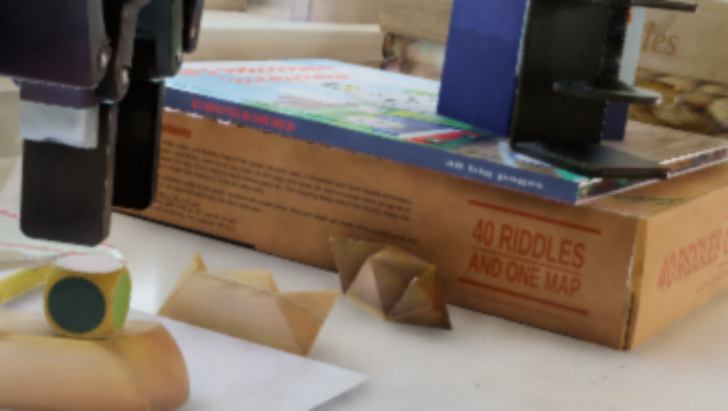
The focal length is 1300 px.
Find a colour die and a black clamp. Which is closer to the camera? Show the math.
Colour die: pixel (83, 300), depth ≈ 36.0 cm
Black clamp: pixel (591, 39), depth ≈ 54.7 cm
Comparison: 36.0 < 54.7
Answer: colour die
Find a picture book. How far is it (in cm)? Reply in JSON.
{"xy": [369, 102], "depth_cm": 62.2}
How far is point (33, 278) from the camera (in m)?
0.469
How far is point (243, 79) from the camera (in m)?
0.634
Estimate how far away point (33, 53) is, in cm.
29.9
